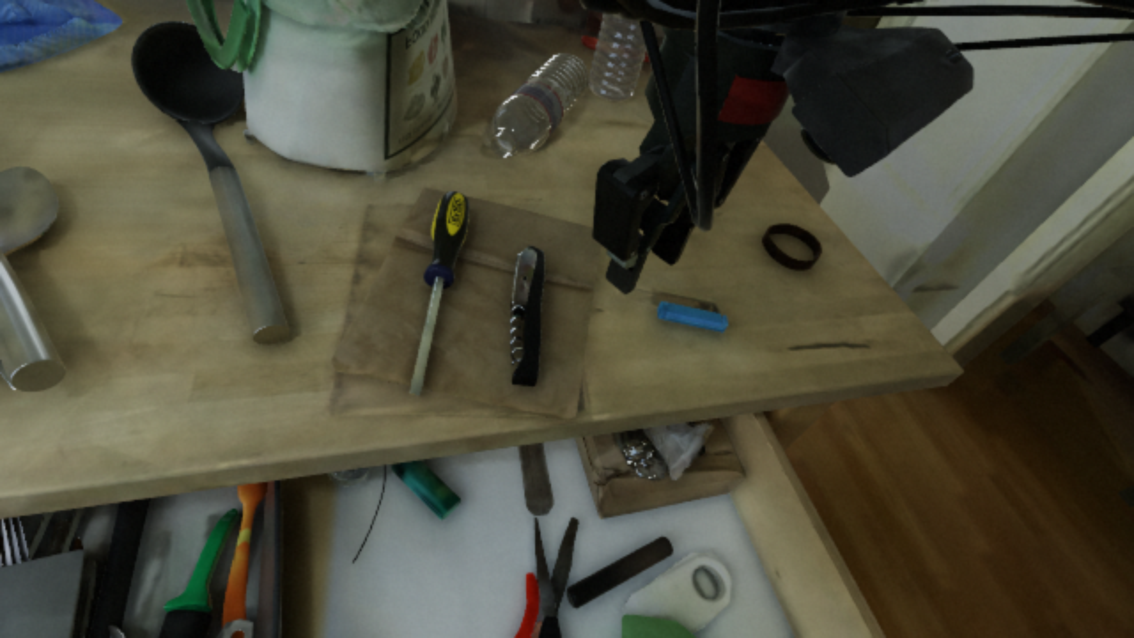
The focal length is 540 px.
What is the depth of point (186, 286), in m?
0.37
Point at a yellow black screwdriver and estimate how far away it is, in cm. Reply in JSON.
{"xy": [443, 222], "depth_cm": 42.6}
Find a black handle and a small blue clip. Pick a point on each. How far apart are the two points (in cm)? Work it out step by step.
Black handle: pixel (660, 548), depth: about 49.2 cm
Small blue clip: pixel (674, 314), depth: about 43.2 cm
Gap across the image: about 21.2 cm
Depth gap = 49.2 - 43.2 = 6.0 cm
Straight-line distance = sqrt(gap across the image^2 + depth gap^2) = sqrt(21.2^2 + 6.0^2) = 22.0 cm
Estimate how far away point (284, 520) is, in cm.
46.5
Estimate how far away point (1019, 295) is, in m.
1.42
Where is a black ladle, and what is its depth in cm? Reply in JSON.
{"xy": [211, 98], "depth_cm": 50.6}
